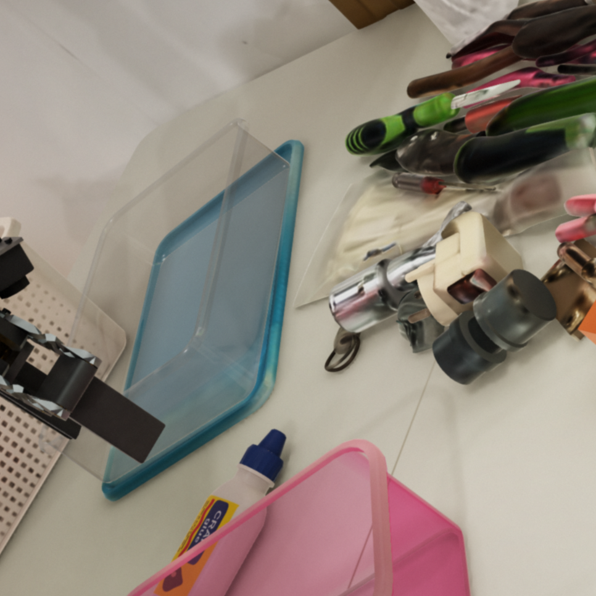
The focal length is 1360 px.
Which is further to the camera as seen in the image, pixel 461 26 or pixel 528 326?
pixel 461 26

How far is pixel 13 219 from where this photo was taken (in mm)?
1022

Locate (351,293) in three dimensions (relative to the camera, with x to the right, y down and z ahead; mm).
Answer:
(31, -3, 782)

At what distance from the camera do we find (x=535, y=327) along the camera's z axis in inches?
25.82

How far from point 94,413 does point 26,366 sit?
0.312 feet

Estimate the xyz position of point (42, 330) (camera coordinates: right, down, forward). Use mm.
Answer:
(-191, 24, 1027)

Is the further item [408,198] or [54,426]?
[408,198]

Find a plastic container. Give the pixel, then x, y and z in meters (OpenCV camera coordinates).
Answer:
(189, 323), at (-0.078, 0.018, 0.987)

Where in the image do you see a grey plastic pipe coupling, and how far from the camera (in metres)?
[463, 361], 0.675 metres

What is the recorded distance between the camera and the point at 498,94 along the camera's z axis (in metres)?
0.839

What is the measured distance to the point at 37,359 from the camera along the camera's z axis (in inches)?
40.38

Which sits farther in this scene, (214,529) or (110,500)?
(110,500)

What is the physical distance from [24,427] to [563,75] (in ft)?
1.584

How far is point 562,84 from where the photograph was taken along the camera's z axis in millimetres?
753

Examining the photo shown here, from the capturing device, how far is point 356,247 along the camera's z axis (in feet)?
2.771

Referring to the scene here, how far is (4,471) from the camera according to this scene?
3.324 feet

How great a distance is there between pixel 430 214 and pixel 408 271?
0.058 metres

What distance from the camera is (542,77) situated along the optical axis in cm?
80.0
